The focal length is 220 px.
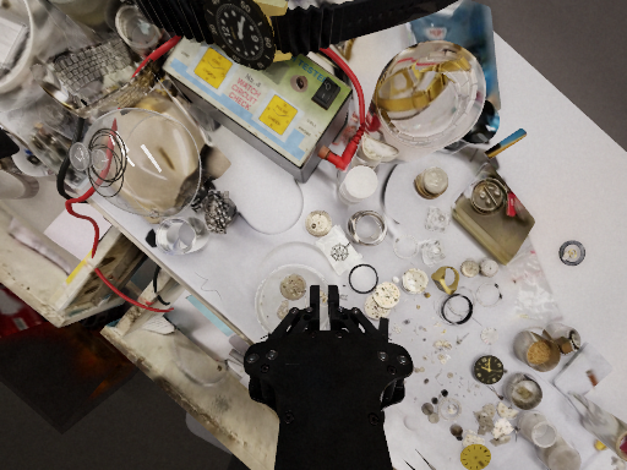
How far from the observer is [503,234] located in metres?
0.213

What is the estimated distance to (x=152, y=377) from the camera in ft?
1.079

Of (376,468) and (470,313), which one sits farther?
(470,313)

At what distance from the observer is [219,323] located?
0.407m

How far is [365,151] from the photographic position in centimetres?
17.5

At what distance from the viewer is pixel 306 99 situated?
0.549 feet

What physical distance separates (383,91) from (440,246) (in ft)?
0.493

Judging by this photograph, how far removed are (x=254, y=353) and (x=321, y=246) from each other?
119 millimetres

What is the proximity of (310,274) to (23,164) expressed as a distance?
569 millimetres

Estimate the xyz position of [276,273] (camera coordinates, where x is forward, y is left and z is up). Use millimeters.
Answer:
(217, 37, -38)

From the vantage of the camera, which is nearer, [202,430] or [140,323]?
[140,323]

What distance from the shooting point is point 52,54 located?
200mm

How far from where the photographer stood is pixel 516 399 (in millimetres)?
217

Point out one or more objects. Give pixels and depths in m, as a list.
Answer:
- gold watch dial (473,452): 0.219 m
- watch tester box (295,115): 0.167 m
- olive tray (507,219): 0.213 m
- clear dome (124,149): 0.146 m

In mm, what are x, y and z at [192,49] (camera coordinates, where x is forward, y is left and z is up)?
(167, 93, 142)

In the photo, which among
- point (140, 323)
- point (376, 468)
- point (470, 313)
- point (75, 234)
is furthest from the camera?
point (75, 234)

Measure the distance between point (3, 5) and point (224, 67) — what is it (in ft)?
0.766

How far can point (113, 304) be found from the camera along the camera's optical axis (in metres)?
0.394
